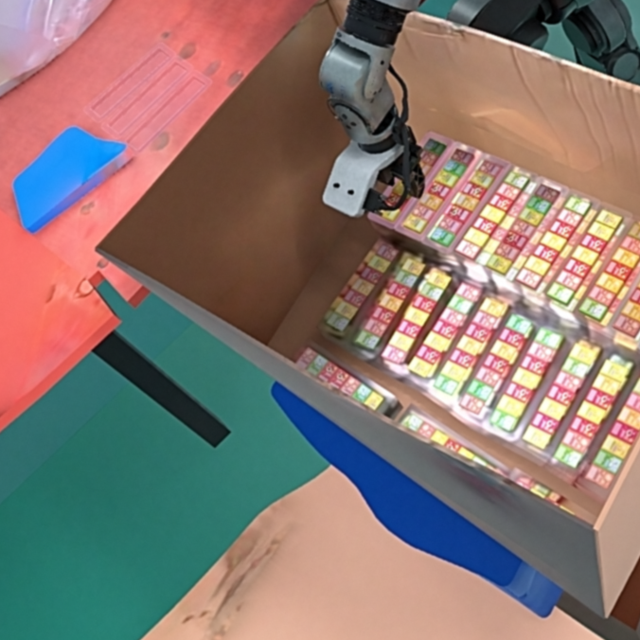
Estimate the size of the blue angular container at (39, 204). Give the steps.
True span ≈ 13.3 cm
Opposite edges: (18, 207), (103, 140)
Apparent span = √((103 − 18)² + (207 − 140)²) = 108 px
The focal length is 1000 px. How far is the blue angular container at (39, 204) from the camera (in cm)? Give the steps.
Depth = focal length × true span ÷ apparent span = 1000 × 13.3 ÷ 108 = 123.1 cm
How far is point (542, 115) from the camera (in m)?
1.05
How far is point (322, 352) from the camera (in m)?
1.16
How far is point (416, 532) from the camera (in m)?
1.05
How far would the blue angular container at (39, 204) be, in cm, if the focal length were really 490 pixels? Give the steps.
Depth = focal length × true span ÷ apparent span = 490 × 13.3 ÷ 108 = 60.3 cm
